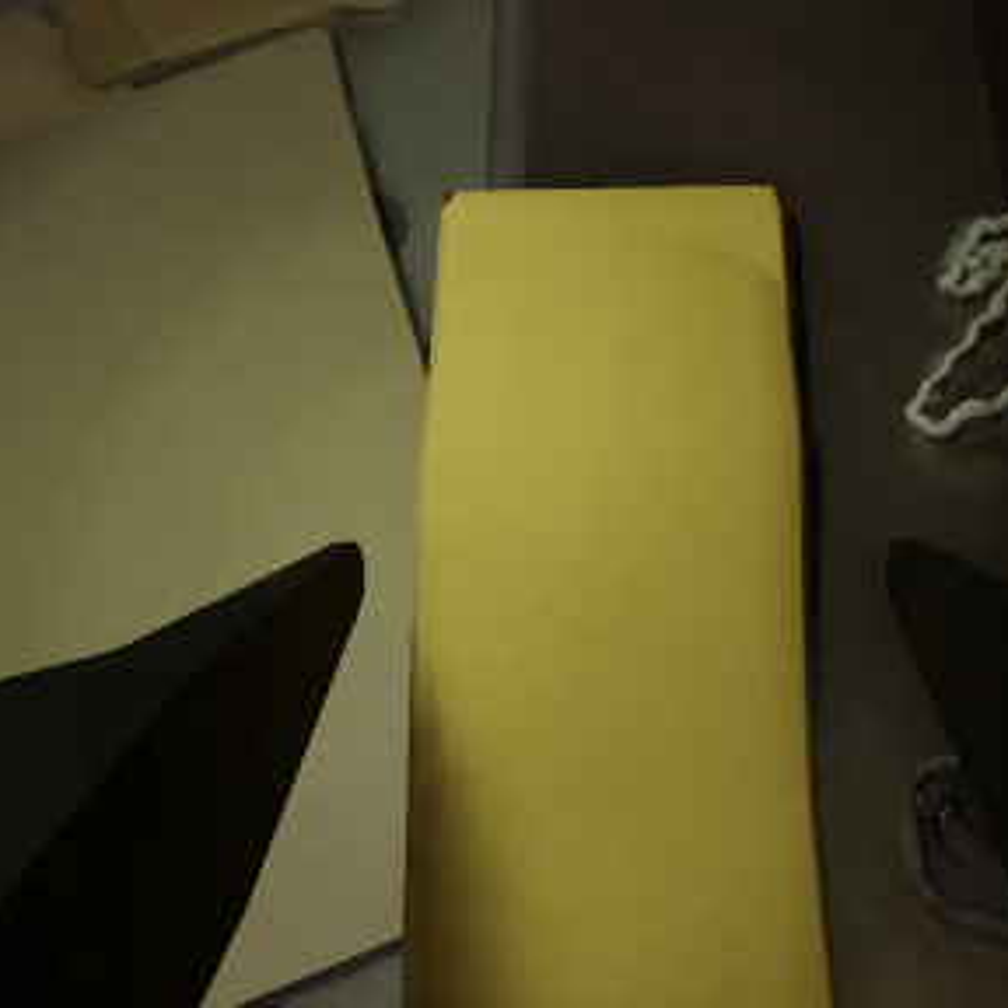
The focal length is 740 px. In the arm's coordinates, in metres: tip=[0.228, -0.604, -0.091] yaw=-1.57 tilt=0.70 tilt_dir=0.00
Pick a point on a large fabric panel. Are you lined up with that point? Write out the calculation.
Large fabric panel: at (15, 57)
Where the gripper would land, going straight down: (624, 562)
Gap right in the image ~ -0.180 m
Gap up in the image ~ 0.173 m
Image right, in the arm's axes = (cos(yaw), sin(yaw)) = (cos(-1.57), sin(-1.57)) = (0.001, -1.000)
Image up, in the arm's axes = (-sin(yaw), cos(yaw)) = (1.000, 0.001)
Move = gap right * image right + gap up * image up = -0.180 * (0.001, -1.000) + 0.173 * (1.000, 0.001) = (0.173, 0.180) m
Target = tip + move = (0.228, -0.604) + (0.173, 0.180) = (0.401, -0.424) m
Length of the move = sqrt(0.173**2 + 0.180**2) = 0.250 m
Lined up (within 0.02 m)? 0.250 >= 0.02, so no
